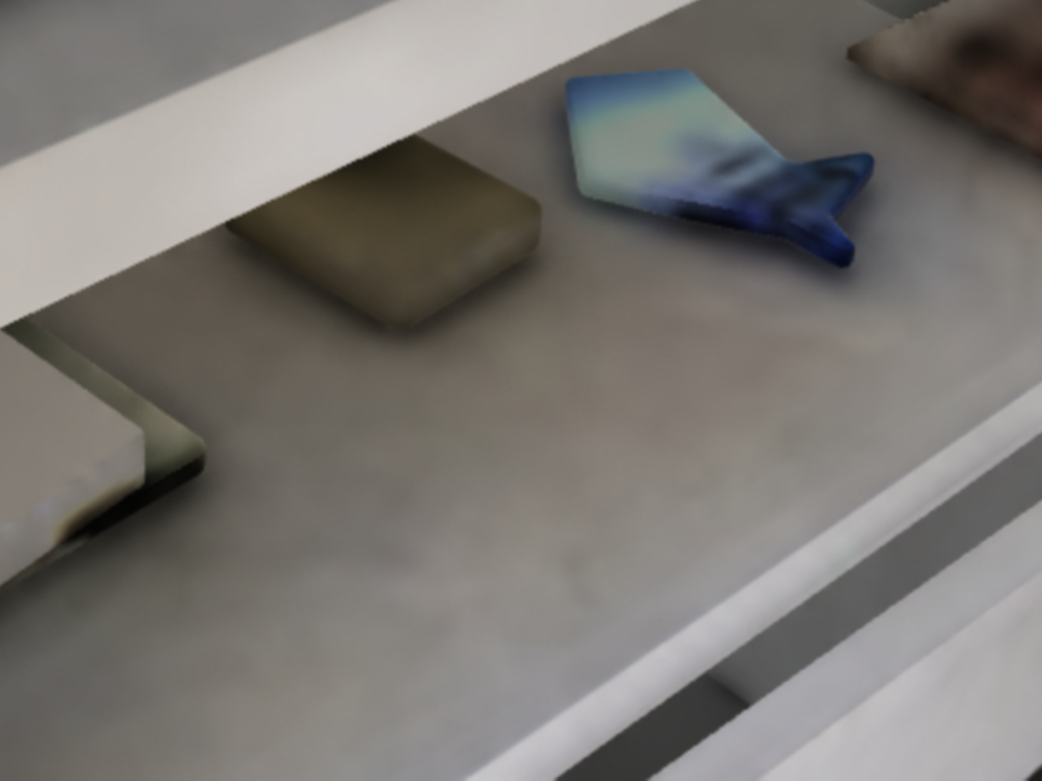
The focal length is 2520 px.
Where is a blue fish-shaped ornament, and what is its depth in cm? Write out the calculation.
Pixel: (741, 183)
Opposite edges: (567, 113), (856, 194)
Size in pixels = √((856 − 567)² + (194 − 113)²) = 300 px
True size ≈ 8.7 cm
Depth = focal length × true size ÷ size in pixels = 2520 × 8.7 ÷ 300 = 73.1 cm
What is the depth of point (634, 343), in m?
0.658
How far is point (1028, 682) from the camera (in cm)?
67.2
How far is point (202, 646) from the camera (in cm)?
55.8
